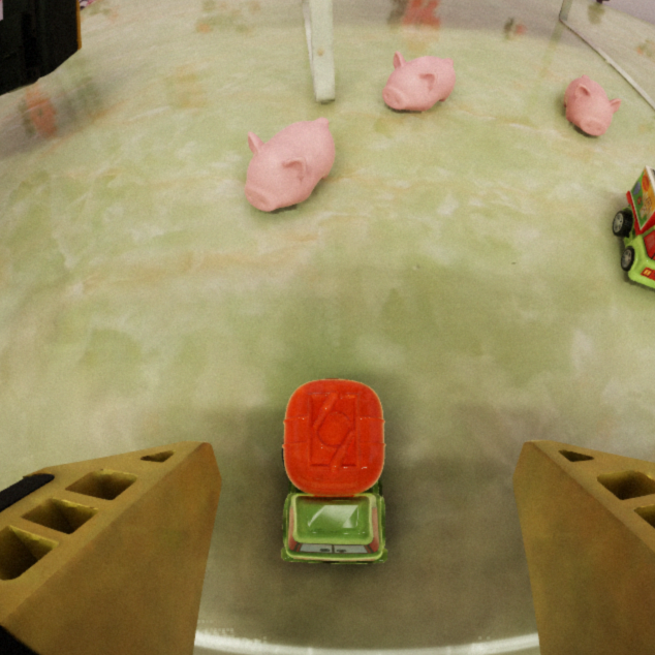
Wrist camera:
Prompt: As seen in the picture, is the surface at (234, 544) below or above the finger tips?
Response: Below

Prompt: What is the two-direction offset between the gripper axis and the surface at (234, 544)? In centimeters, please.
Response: 4.3 centimeters to the left, then 4.7 centimeters down

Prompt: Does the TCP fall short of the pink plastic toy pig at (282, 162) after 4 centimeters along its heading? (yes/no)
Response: Yes

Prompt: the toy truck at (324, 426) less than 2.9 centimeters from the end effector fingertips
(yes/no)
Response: Yes

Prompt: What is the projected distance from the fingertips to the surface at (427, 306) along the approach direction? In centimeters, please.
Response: 7.9 centimeters

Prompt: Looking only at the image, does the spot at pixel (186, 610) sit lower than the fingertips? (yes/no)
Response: Yes

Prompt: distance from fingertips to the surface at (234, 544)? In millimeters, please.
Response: 64 millimeters

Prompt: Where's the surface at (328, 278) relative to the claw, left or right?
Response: Left

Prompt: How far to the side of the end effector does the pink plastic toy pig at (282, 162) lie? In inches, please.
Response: 1.4 inches to the left

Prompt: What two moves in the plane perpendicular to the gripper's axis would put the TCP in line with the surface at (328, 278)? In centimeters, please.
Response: 1.6 centimeters to the left, then 1.1 centimeters up

